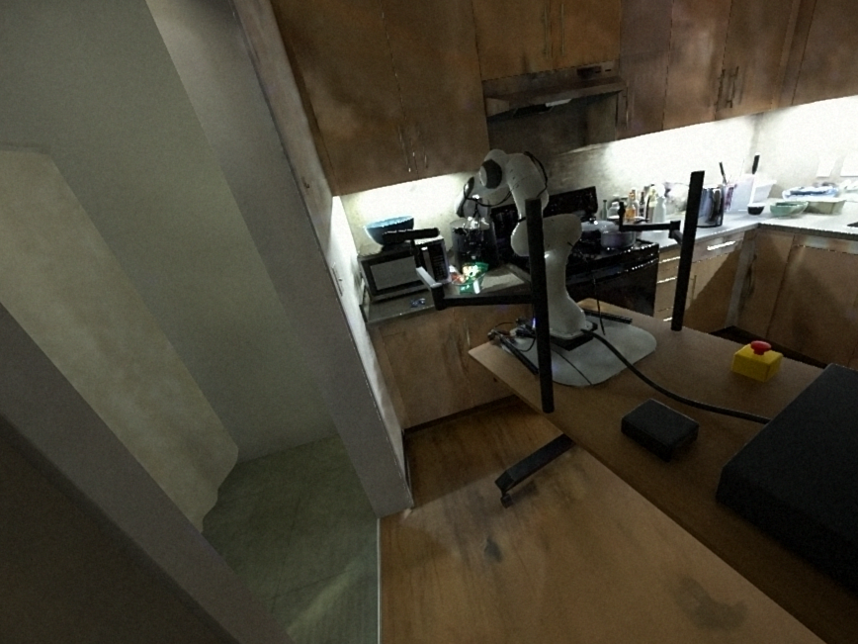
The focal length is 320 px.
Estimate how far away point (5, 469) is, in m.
0.18
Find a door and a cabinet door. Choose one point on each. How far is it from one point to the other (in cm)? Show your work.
Door: at (526, 45), depth ≈ 156.0 cm
Cabinet door: at (364, 62), depth ≈ 143.3 cm
Difference in the image plane ≈ 77.5 cm
Depth difference = 156.0 - 143.3 = 12.7 cm
Straight-line distance = √(difference in the image plane² + depth difference²) = √(77.5² + 12.7²) = 78.5 cm
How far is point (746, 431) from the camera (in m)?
0.73
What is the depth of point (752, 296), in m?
2.13
